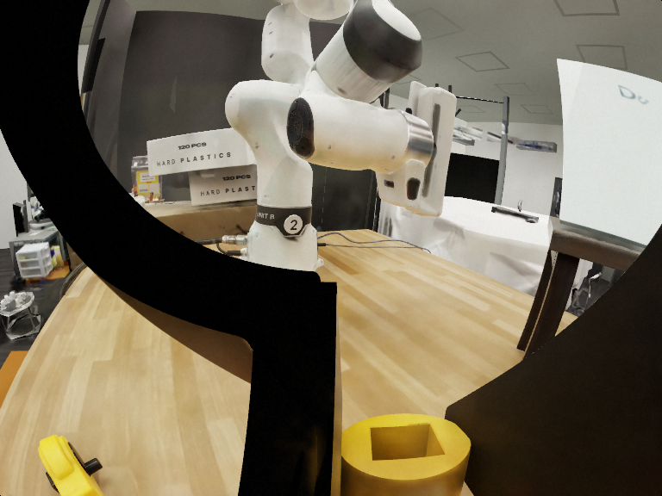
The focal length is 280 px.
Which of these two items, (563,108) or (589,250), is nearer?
(589,250)

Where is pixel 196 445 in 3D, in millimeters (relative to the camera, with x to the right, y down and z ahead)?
(-114, 168, 182)

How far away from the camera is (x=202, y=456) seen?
173 mm

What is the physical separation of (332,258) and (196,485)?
0.58 meters

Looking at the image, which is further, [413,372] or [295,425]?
[413,372]

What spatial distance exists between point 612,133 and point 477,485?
13.49 inches

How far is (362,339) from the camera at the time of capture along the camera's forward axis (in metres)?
0.37

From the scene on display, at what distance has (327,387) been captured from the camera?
0.04 meters

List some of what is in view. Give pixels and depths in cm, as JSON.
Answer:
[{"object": "white box", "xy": [205, 146], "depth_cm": 73.4}, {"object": "yellow toy tape measure", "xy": [96, 466], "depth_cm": 11.1}]

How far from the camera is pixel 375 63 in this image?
251 mm

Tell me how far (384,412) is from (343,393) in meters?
0.05

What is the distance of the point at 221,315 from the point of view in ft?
0.07

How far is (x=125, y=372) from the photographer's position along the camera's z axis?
24.3cm

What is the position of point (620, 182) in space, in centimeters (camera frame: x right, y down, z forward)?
(26.1, -5.9, 15.7)

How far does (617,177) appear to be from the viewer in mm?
159

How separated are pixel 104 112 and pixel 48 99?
198.5 centimetres

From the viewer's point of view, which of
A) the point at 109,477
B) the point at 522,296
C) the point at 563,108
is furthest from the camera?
the point at 522,296

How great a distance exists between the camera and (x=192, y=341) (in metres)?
0.02
